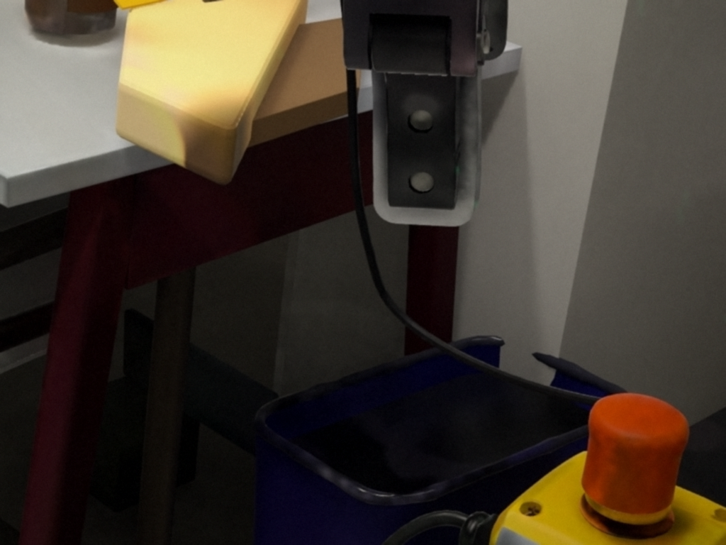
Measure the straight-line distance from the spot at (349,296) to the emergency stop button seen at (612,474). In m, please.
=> around 1.53 meters
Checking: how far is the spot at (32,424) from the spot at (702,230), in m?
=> around 0.99 meters
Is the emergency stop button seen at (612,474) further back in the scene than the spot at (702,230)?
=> nope
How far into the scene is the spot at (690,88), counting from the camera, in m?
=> around 1.90 meters
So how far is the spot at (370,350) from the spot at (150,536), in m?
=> around 0.43 meters
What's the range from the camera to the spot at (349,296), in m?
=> around 2.11 meters
